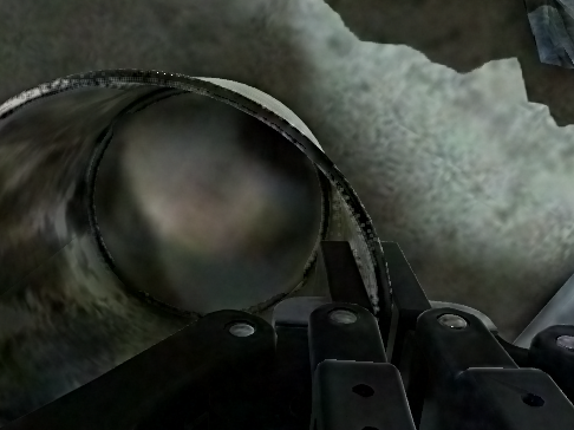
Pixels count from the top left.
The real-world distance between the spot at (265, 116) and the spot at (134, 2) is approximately 0.13 metres.
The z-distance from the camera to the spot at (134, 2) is 0.24 metres.
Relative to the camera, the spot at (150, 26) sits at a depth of 0.24 metres.
